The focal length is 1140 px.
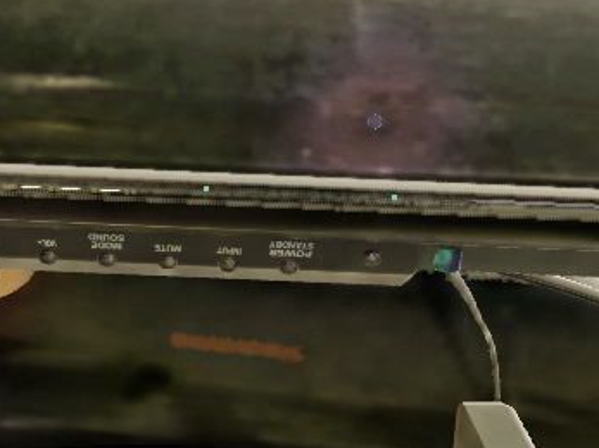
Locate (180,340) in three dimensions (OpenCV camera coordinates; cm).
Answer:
(-3.6, 3.6, 34.5)

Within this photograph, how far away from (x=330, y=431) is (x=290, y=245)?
14.5cm

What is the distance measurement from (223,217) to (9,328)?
0.134 m

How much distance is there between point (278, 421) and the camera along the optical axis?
36.6 centimetres

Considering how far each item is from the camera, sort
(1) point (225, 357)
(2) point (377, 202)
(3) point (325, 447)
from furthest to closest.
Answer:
(3) point (325, 447) → (1) point (225, 357) → (2) point (377, 202)

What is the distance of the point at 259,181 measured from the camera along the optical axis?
233 millimetres

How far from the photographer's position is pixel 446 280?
1.112 ft

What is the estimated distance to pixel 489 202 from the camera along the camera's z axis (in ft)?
0.773

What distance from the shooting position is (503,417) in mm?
155

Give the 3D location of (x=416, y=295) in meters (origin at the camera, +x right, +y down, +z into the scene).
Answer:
(0.035, 0.021, 0.341)

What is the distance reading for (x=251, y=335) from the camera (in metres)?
0.346

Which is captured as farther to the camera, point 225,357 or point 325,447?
point 325,447

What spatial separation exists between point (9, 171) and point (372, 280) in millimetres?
83

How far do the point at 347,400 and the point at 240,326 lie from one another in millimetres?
46

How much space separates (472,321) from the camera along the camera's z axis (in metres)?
0.348

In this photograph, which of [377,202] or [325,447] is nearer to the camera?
[377,202]

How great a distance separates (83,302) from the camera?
13.21 inches
